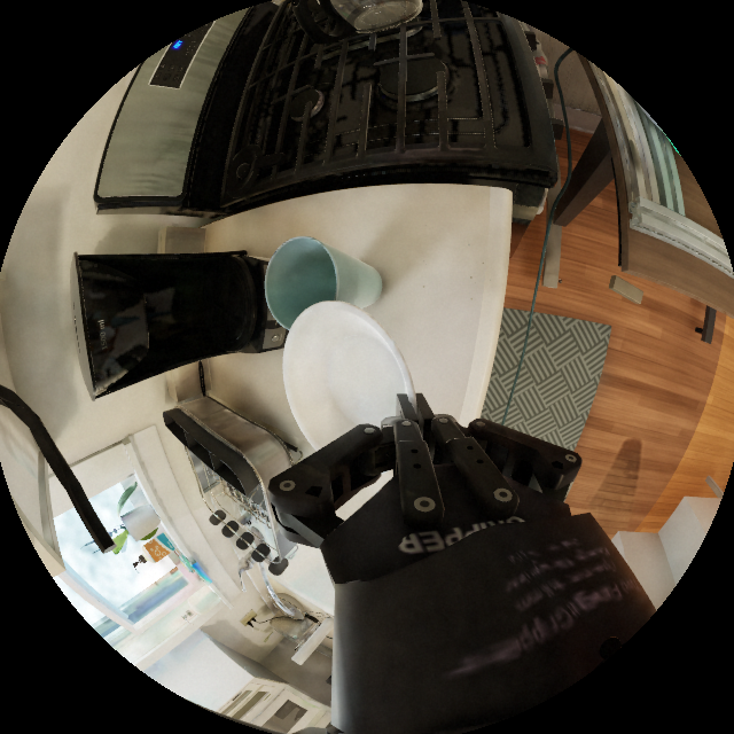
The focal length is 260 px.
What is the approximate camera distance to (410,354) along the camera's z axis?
0.328 meters

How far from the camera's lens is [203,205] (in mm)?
370

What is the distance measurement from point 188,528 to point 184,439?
42.9cm

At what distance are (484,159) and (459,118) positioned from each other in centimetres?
12.6

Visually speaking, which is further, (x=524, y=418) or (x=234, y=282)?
(x=524, y=418)

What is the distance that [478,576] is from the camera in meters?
0.029

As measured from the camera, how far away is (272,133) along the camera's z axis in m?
0.354

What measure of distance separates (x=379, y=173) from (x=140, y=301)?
13.52 inches

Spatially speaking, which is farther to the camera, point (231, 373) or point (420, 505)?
point (231, 373)

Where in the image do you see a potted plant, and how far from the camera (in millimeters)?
[135,526], 390 millimeters

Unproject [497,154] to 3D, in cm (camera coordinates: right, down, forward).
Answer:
(13.6, -22.2, 18.4)

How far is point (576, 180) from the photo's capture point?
0.410 m

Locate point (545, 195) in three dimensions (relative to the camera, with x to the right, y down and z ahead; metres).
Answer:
(0.277, -0.266, 0.276)

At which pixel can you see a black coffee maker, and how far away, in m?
(184, 317), 0.402 m

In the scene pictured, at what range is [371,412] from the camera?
0.217m

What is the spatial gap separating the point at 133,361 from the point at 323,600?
1.102 meters

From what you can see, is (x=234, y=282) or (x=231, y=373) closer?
(x=234, y=282)

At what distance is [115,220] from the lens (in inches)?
11.43

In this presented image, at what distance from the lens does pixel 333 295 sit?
31.9 centimetres
